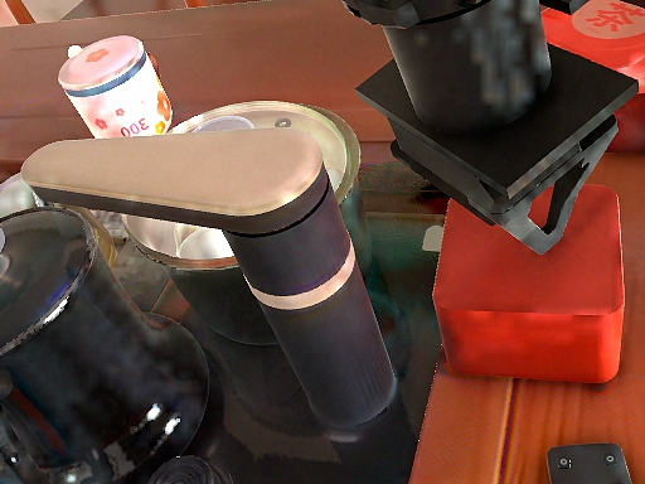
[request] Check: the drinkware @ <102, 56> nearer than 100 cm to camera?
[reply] yes
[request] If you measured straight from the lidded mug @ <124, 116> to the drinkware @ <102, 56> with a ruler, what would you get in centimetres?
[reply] 5.6
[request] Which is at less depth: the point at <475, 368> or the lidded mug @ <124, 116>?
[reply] point at <475, 368>
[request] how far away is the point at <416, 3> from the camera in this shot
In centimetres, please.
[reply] 21.8
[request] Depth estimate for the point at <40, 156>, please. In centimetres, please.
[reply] 35.2
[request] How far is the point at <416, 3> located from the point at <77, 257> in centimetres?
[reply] 23.3
